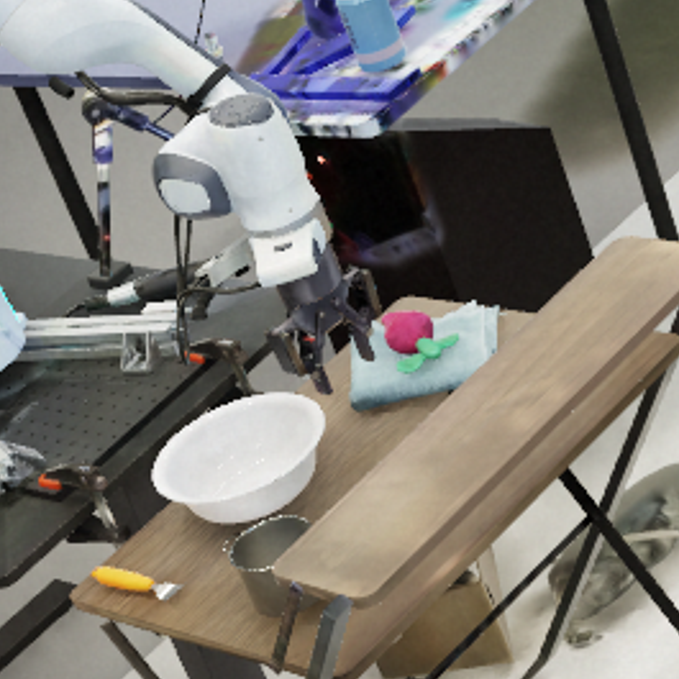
### Say which is nearer to the lens: the blue can at (385, 44) or the beetroot plushie at (406, 324).
The beetroot plushie.

### Along the viewing direction, how far away is the spot at (652, 506)?
3.69 m.

### Where along the depth axis is the white bowl at (252, 472), counting from the camera?
2.96 m.

### What distance separates the spot at (221, 667) from the camera?
3.27 m.

